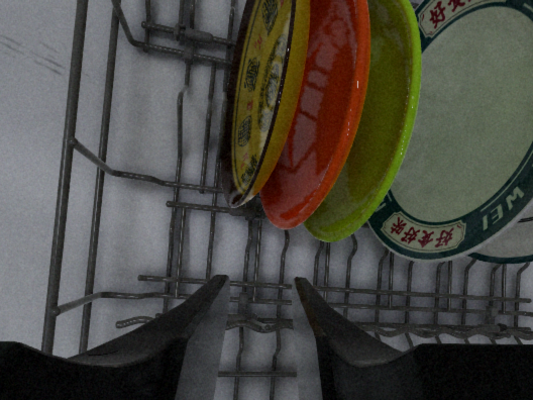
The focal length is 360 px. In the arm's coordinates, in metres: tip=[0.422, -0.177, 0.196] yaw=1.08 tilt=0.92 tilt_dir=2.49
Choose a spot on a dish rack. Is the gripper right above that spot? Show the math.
Dish rack: at (57, 246)
Spot straight below the gripper: (230, 259)
Gap right in the picture ≈ -0.091 m
Gap up in the picture ≈ 0.008 m
Picture right, in the arm's axes = (cos(yaw), sin(yaw)) = (cos(1.08), sin(1.08)) = (0.471, 0.882)
Picture up, in the arm's axes = (-sin(yaw), cos(yaw)) = (-0.882, 0.471)
Move = gap right × picture right + gap up × picture up = -0.091 × (0.471, 0.882) + 0.008 × (-0.882, 0.471) = (-0.050, -0.076) m
Goal = tip + move = (0.422, -0.177) + (-0.050, -0.076) = (0.372, -0.253) m
Length of the move = √((-0.050)² + (-0.076)²) = 0.091 m
Lined up (within 0.02 m)? 0.091 ≥ 0.02, so no
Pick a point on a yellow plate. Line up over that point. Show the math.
Yellow plate: at (276, 52)
Spot straight below the gripper: (230, 259)
Gap right in the picture ≈ 0.019 m
Gap up in the picture ≈ 0.130 m
Picture right, in the arm's axes = (cos(yaw), sin(yaw)) = (cos(1.08), sin(1.08)) = (0.471, 0.882)
Picture up, in the arm's axes = (-sin(yaw), cos(yaw)) = (-0.882, 0.471)
Move = gap right × picture right + gap up × picture up = 0.019 × (0.471, 0.882) + 0.130 × (-0.882, 0.471) = (-0.106, 0.078) m
Goal = tip + move = (0.422, -0.177) + (-0.106, 0.078) = (0.316, -0.099) m
Length of the move = √((-0.106)² + 0.078²) = 0.132 m
Lined up before moving (within 0.02 m)? 0.132 ≥ 0.02, so no
